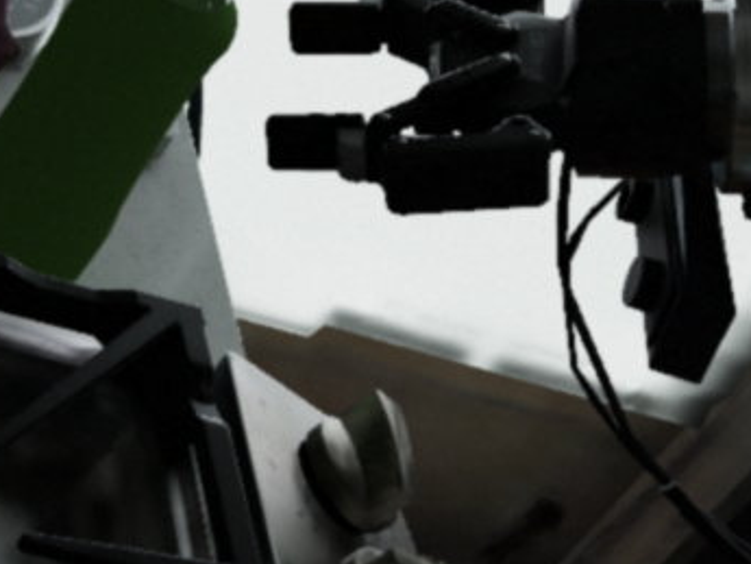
Find the true width of the range knob seen at (362, 488). (Unit: centimetres) Round it. Leave out the unit. -> 5
